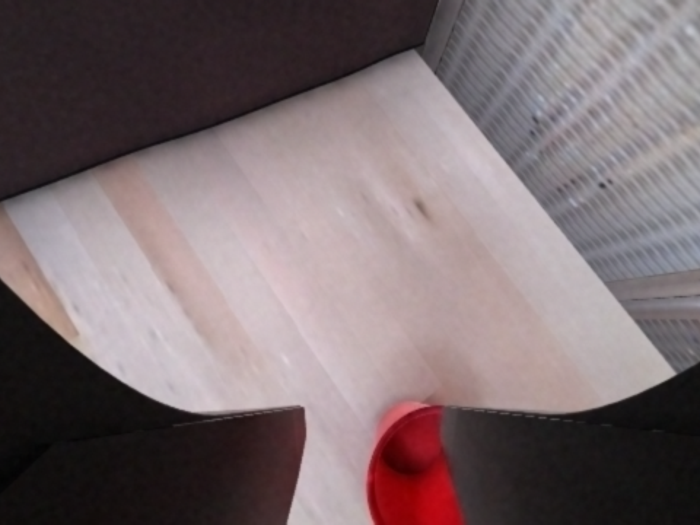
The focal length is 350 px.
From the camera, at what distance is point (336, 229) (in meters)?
0.29

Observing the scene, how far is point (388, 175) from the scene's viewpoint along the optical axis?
0.30m

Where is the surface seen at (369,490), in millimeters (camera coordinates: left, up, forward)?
(-11, -115, 176)

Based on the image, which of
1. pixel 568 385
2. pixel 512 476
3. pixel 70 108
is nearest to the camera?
pixel 512 476

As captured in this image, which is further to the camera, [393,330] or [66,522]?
[393,330]

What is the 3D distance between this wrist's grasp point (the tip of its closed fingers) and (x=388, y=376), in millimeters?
165

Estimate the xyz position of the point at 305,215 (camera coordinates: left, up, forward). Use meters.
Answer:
(0.035, 0.039, 0.288)

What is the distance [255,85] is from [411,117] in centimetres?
13.3

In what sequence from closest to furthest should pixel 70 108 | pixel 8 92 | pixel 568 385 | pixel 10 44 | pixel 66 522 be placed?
pixel 66 522 < pixel 10 44 < pixel 8 92 < pixel 70 108 < pixel 568 385

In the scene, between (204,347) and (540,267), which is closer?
(204,347)

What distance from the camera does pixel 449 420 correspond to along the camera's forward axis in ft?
0.31

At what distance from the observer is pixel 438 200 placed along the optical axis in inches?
11.60

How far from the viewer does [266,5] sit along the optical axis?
0.21 metres

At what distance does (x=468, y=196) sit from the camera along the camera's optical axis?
0.973 feet

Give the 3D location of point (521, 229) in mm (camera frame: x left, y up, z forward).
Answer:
(-148, 28, 293)

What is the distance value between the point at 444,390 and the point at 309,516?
130mm

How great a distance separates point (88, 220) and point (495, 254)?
0.33 m

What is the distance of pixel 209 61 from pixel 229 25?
30 millimetres

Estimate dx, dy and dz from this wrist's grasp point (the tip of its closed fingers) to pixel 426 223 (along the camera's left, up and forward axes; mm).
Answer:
(-58, 81, 183)

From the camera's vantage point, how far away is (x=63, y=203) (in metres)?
0.28

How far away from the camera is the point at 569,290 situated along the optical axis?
0.931ft

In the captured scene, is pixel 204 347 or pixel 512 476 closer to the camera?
pixel 512 476

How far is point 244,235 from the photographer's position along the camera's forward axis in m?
0.28

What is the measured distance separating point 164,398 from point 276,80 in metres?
0.26

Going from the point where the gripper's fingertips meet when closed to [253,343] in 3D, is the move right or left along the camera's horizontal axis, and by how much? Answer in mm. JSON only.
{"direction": "left", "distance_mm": 79}

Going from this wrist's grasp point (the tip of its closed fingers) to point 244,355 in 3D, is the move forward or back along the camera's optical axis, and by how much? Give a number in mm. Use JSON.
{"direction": "forward", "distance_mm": 158}

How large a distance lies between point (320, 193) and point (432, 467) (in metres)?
0.23
